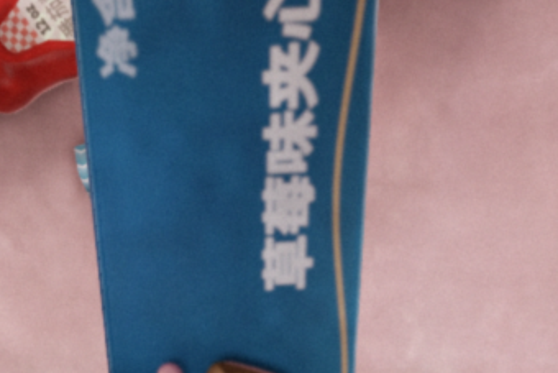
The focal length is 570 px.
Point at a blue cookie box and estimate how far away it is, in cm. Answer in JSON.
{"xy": [233, 25], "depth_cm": 8.2}
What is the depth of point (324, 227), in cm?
9.2
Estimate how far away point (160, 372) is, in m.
0.100
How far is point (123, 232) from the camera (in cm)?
9.2
